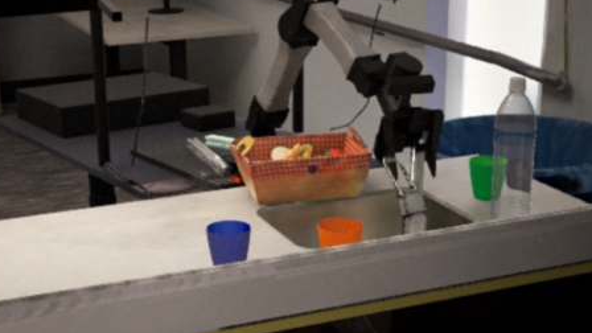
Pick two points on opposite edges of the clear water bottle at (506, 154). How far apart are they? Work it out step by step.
True size: about 7.2 cm
Edge pixels: (492, 154), (533, 156)
Size in pixels = sqrt((533 - 492)^2 + (156 - 154)^2) = 41 px
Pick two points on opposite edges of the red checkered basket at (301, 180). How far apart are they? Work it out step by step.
True size: about 27.0 cm
Edge pixels: (240, 172), (371, 159)
Size in pixels = sqrt((371 - 240)^2 + (172 - 159)^2) = 132 px
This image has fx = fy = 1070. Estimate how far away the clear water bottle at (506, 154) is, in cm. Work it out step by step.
Distance from the camera = focal length * true size / size in pixels = 1070 * 7.2 / 41 = 187.9 cm
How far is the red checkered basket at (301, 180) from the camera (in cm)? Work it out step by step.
Distance from the camera = focal length * true size / size in pixels = 1070 * 27.0 / 132 = 218.9 cm
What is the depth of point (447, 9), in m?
3.84
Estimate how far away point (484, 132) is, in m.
3.00
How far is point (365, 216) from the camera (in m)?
2.28
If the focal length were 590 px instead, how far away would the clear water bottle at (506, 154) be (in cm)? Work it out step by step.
Distance from the camera = focal length * true size / size in pixels = 590 * 7.2 / 41 = 103.6 cm
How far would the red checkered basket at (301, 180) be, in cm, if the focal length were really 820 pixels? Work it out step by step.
Distance from the camera = focal length * true size / size in pixels = 820 * 27.0 / 132 = 167.7 cm
